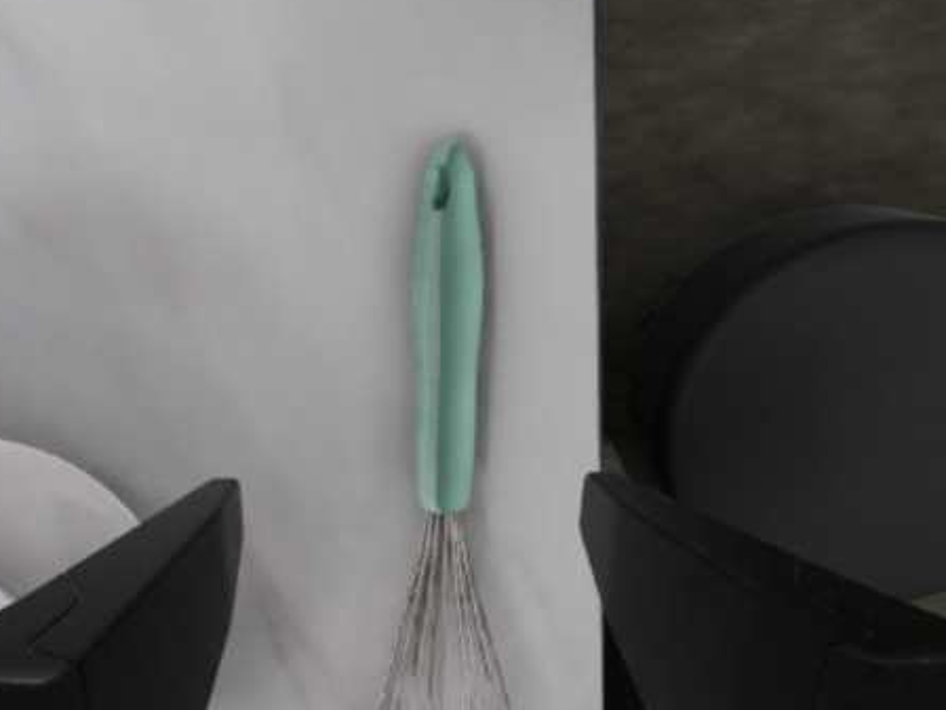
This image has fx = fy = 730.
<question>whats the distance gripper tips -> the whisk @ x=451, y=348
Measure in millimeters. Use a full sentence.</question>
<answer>From the fingertips, the distance to the whisk comes to 145 mm.</answer>
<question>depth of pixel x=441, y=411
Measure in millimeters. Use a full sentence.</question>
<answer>Pixel x=441, y=411 appears at a camera distance of 259 mm.</answer>
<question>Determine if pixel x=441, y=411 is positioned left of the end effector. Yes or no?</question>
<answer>no</answer>
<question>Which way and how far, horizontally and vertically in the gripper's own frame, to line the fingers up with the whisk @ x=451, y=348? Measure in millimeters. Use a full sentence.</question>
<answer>The sideways and vertical offset from the gripper's axis to the whisk @ x=451, y=348 is 24 mm right and 20 mm down.</answer>
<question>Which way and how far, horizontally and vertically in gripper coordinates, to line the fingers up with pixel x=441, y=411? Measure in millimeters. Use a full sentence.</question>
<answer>The in-plane displacement from the gripper axis to pixel x=441, y=411 amounts to 21 mm right and 43 mm down.</answer>
